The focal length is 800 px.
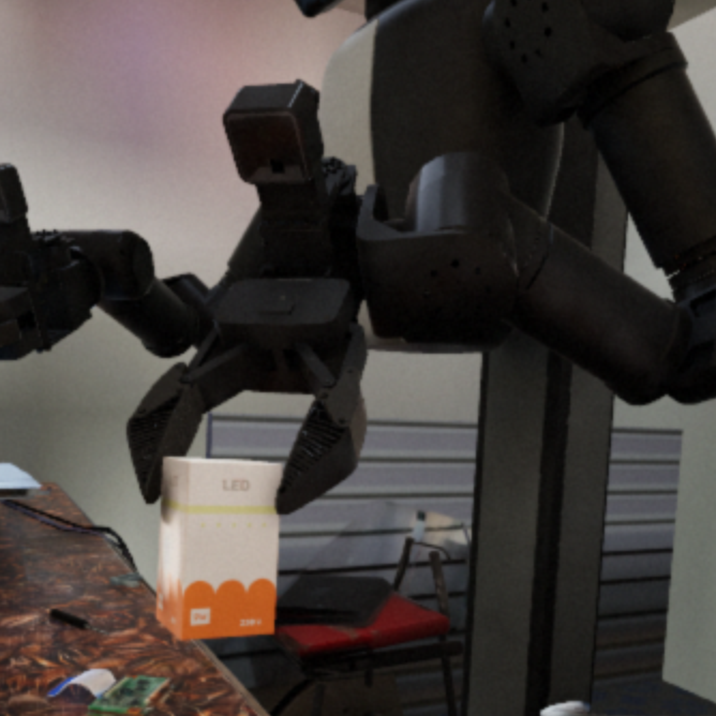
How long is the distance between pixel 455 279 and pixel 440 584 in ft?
4.915

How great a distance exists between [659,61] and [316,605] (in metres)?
1.464

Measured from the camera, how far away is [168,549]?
40.2 cm

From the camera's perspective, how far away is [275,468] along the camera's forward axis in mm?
402

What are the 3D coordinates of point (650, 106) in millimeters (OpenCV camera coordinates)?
(233, -196, 672)

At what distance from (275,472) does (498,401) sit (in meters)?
0.638

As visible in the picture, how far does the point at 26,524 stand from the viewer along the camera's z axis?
1.096 metres

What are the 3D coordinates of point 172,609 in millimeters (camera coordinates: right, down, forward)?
(-93, 126, 388)

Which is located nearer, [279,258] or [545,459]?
[279,258]

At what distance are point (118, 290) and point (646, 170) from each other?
0.552 meters

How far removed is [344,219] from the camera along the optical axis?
564mm

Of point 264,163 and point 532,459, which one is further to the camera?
point 532,459

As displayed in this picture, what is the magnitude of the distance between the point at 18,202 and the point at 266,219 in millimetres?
356

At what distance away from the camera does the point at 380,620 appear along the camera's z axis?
5.884 feet

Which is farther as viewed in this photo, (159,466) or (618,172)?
(618,172)

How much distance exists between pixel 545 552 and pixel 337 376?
54.8 centimetres

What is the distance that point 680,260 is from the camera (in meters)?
0.678

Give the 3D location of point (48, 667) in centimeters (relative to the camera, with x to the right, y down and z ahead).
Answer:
(-21.6, 21.6, 53.4)

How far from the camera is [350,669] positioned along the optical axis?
1.692 meters

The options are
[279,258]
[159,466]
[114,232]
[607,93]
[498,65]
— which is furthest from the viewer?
[114,232]

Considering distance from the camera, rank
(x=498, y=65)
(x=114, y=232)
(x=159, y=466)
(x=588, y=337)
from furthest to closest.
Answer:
(x=114, y=232)
(x=498, y=65)
(x=588, y=337)
(x=159, y=466)

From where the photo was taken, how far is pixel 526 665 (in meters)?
0.917

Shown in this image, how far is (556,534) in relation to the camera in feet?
3.000
